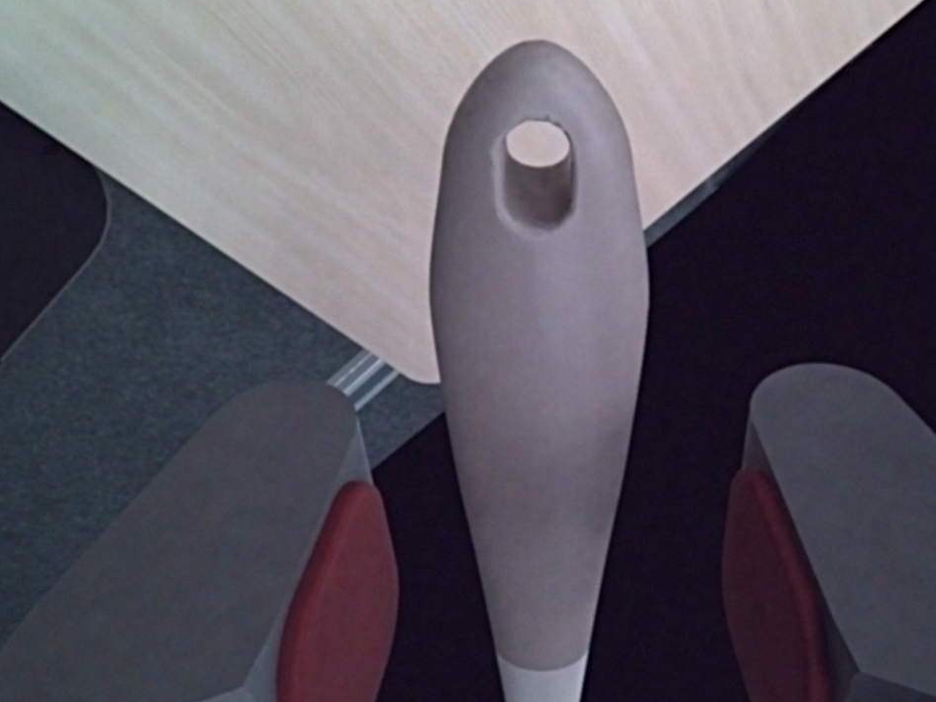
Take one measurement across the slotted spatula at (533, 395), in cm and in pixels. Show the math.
True span ≈ 2.5 cm
Endpoints: (442, 395), (636, 395)
Span in pixels = 636 − 442 = 194 px
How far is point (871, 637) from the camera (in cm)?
9.5
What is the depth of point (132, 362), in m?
1.278
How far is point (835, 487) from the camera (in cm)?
11.0
